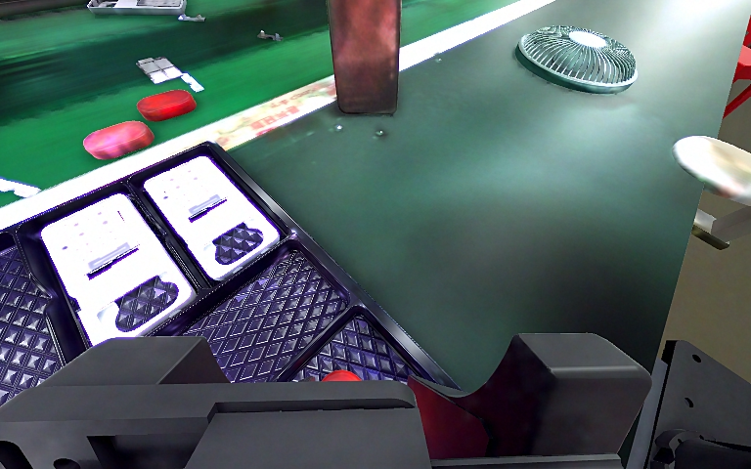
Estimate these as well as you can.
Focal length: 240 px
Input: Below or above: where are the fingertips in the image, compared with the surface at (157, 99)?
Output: below
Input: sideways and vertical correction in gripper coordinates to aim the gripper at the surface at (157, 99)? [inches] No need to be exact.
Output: 10 in left, then 7 in up
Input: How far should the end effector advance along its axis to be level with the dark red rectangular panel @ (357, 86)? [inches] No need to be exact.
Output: about 10 in
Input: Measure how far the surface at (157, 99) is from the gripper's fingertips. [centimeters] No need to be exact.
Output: about 38 cm
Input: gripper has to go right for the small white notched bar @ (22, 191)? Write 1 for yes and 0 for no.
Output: 0
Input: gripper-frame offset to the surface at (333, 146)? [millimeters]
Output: 33 mm left, then 136 mm up, then 208 mm forward
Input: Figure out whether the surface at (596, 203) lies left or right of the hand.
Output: right
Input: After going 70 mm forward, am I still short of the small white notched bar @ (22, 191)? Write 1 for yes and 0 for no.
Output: 1
